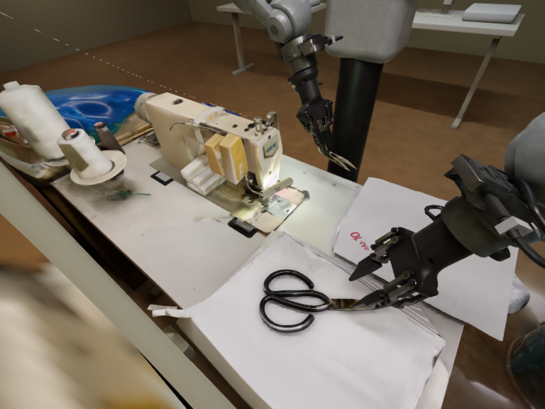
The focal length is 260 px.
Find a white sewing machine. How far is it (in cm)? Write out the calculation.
Position in the image: (173, 116)
Edge pixels: (144, 101), (302, 200)
Size in pixels = sqrt((302 - 144)^2 + (200 - 101)^2) = 186 px
Real size ≈ 51.8 cm
Distance from the camera = focal length * real size / size in pixels = 260 * 51.8 / 186 = 72.4 cm
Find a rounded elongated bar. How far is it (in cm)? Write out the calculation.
Position in the image: (274, 189)
Edge pixels: (259, 196), (292, 179)
Size in pixels = sqrt((292 - 259)^2 + (196 - 179)^2) = 37 px
Real size ≈ 8.8 cm
Distance from the camera = focal length * real size / size in pixels = 260 * 8.8 / 37 = 61.8 cm
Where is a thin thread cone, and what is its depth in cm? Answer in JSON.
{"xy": [79, 157], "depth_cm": 59.8}
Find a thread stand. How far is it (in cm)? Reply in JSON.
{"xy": [116, 158], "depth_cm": 68.8}
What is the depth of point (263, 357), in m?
0.382
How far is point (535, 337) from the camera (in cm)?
93.4
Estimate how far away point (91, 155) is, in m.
0.615
